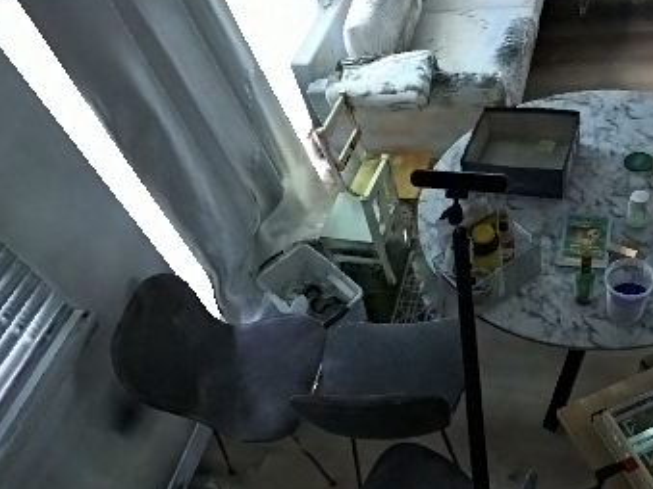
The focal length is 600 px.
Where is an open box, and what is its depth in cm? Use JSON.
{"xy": [497, 141], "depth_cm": 200.1}
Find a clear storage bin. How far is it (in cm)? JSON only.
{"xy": [532, 268], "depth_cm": 160.9}
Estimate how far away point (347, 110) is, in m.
2.648
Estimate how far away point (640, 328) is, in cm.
148.9
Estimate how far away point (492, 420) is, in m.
2.226
